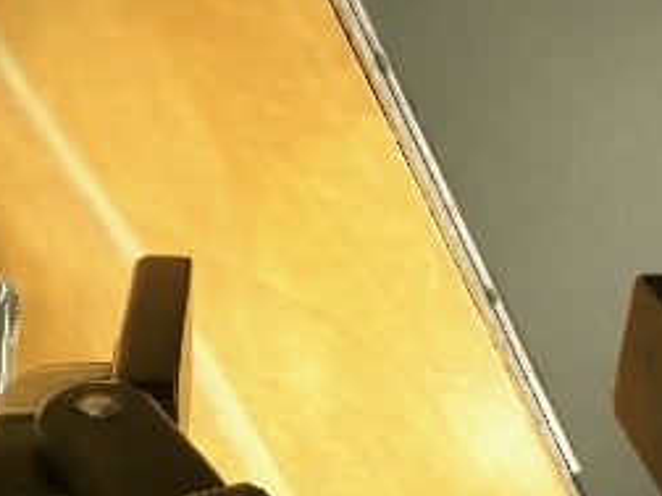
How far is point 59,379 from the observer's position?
0.13 m

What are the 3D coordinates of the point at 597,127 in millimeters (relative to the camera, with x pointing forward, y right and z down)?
(442, 99, -45)

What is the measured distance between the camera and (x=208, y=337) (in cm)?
23.7

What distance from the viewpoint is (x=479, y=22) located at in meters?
0.43

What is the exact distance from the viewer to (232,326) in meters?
0.24

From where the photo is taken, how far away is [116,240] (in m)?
0.23

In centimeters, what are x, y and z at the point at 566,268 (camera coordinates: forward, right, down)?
(46.3, 9.1, 0.8)

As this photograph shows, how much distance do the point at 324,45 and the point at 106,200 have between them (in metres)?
0.05

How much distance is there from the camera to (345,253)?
9.12 inches

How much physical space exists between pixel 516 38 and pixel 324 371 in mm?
224

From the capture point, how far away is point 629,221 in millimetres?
456

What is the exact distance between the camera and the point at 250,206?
227 millimetres

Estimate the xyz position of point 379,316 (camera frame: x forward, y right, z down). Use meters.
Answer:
(0.237, 0.010, 0.014)

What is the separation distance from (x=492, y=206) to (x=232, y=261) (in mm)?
236

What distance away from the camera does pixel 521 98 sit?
0.44 metres
